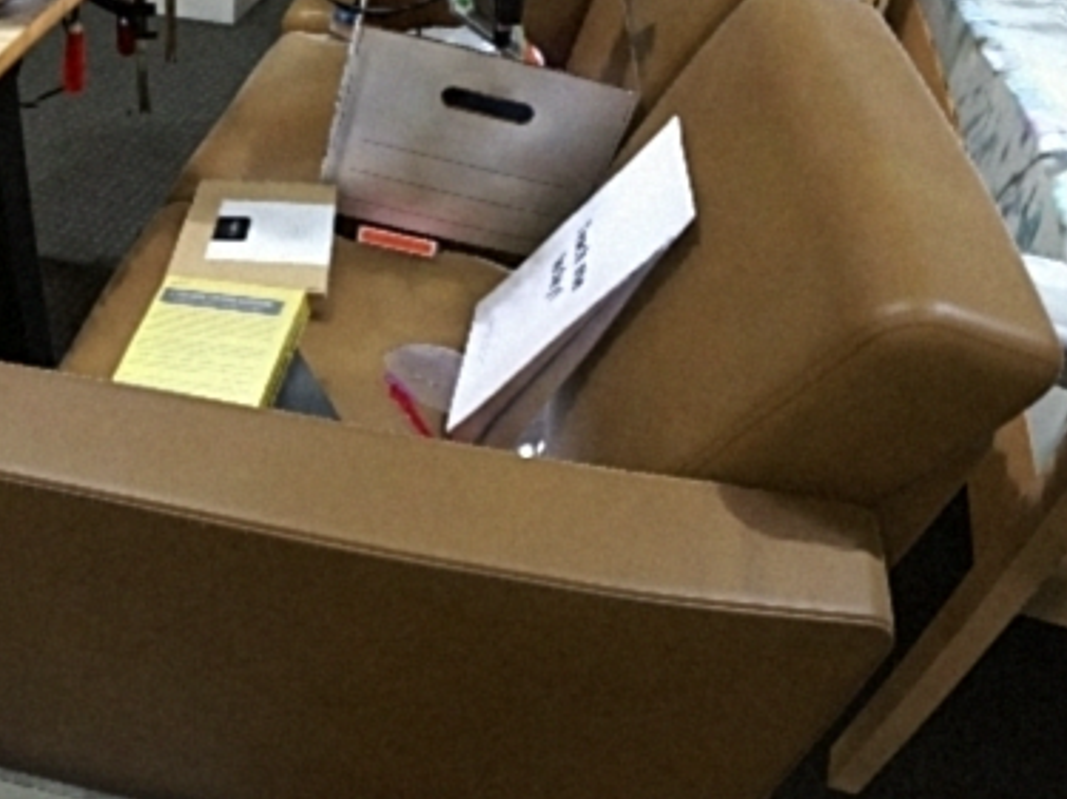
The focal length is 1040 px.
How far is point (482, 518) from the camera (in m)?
0.59
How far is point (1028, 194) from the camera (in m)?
1.19
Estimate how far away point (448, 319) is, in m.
1.09
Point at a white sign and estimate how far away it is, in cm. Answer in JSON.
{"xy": [505, 371], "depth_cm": 90.3}
